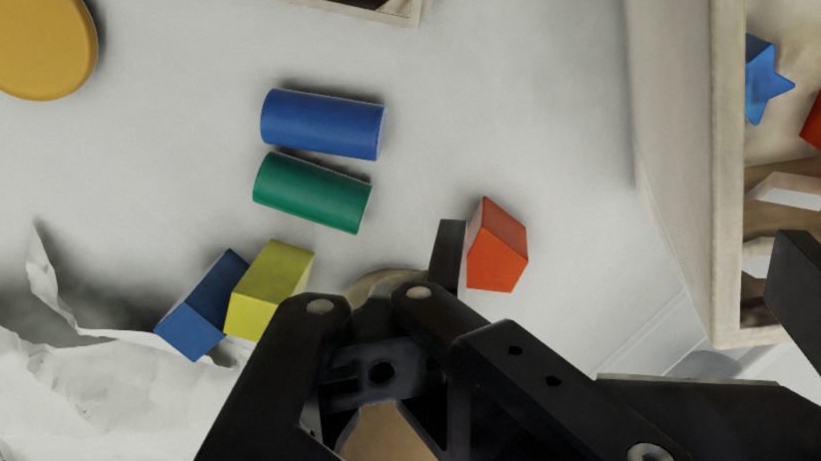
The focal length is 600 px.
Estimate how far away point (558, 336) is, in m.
0.394
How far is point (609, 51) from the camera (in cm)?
31.4
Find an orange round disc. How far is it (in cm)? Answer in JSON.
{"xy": [35, 6], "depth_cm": 29.8}
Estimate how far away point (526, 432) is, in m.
0.091
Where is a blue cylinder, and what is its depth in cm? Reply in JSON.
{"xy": [331, 126], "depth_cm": 30.9}
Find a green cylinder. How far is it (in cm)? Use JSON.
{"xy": [336, 212], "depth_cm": 32.9}
